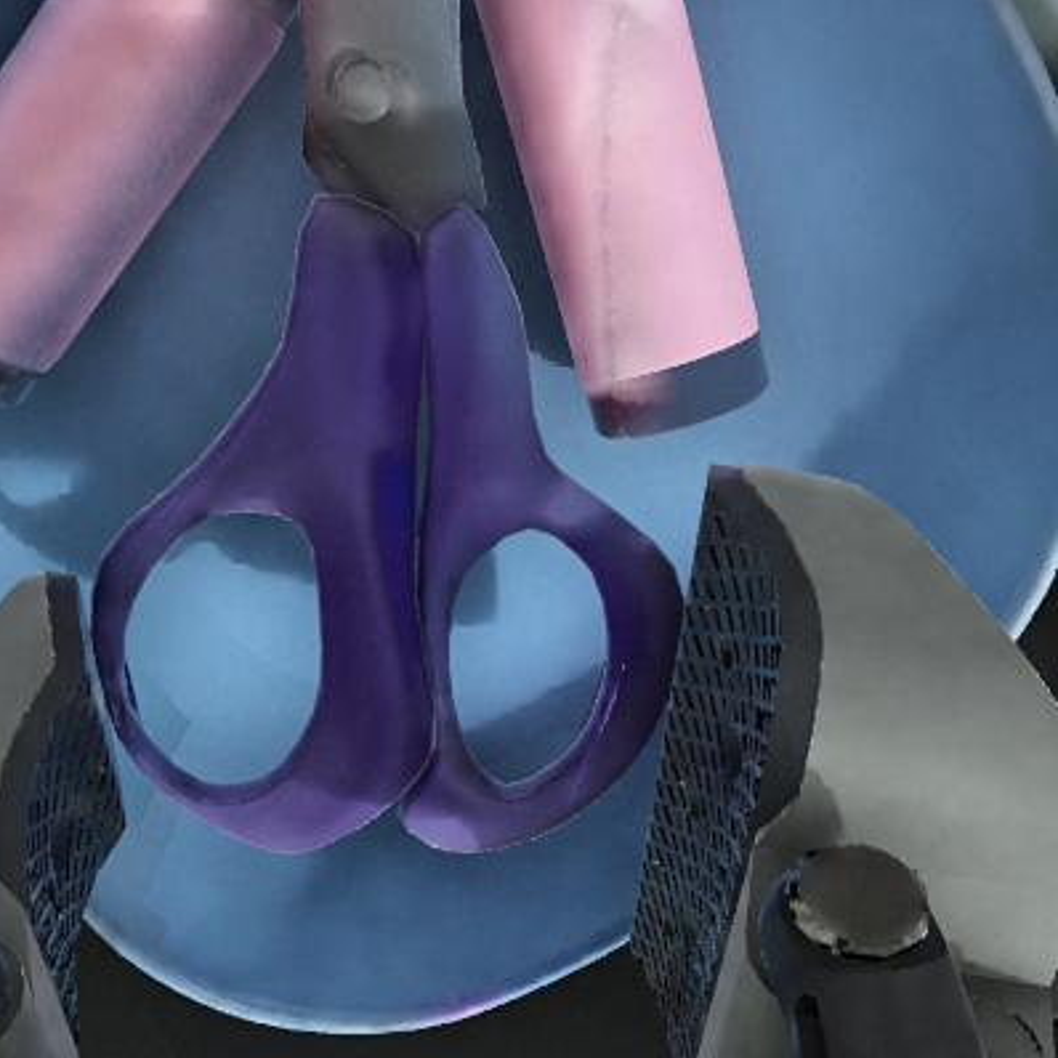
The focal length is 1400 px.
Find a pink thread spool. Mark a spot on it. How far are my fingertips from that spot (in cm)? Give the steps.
Where the fingertips would meet: pixel (385, 584), depth ≈ 13.4 cm
Pink thread spool: pixel (655, 160), depth ≈ 12.6 cm
Ahead = object depth - fingertip depth = 12.6 - 13.4 = -0.8 cm
Right of the fingertips ≈ 2.4 cm
Down from the fingertips ≈ -3.8 cm
Total distance = √(ahead² + right² + down²) = √((-0.8)² + 2.4² + (-3.8)²) = 4.6 cm
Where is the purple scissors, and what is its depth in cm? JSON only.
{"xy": [487, 463], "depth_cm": 12.5}
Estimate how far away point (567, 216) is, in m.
0.131
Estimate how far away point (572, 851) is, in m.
0.158
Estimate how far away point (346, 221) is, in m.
0.117
